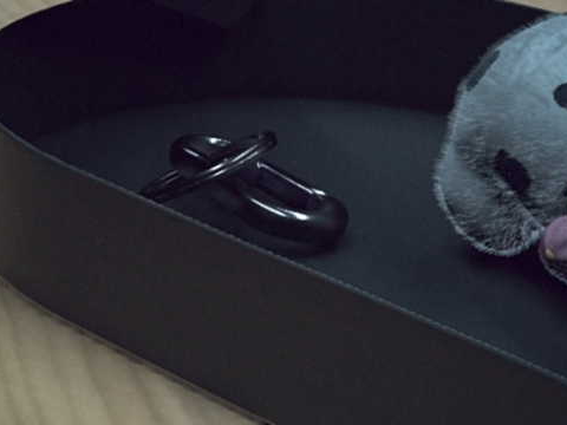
<question>How far from the camera would you say point (323, 5) is?</question>
<answer>0.460 meters</answer>
<question>How far from the camera would you say the silver carabiner keychain at (307, 221) is?</question>
<answer>0.374 meters</answer>
<question>How far from the camera would you say point (141, 77) is?</question>
<answer>0.449 meters</answer>
<question>How far from the camera would you say point (379, 331) is?</question>
<answer>0.294 meters</answer>
<question>How far from the camera would you say point (305, 104) is?</question>
<answer>0.465 meters</answer>
<question>How far from the camera would you say point (530, 399) is?</question>
<answer>0.277 meters</answer>
<question>At what distance from the camera does point (306, 319) appear?</question>
<answer>0.304 meters</answer>
